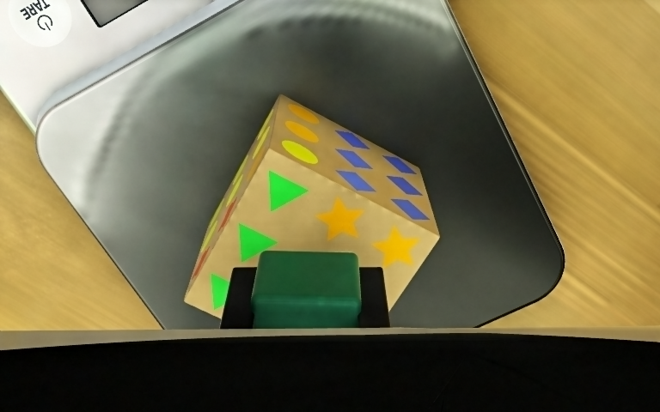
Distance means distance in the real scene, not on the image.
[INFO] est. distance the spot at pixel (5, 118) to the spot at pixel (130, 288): 8 centimeters
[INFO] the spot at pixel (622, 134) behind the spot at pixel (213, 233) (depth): 5 centimeters
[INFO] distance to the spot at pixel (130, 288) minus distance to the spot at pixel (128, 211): 4 centimeters
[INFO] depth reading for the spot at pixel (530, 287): 29 centimeters
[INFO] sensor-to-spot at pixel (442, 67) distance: 26 centimeters
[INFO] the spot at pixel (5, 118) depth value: 29 centimeters
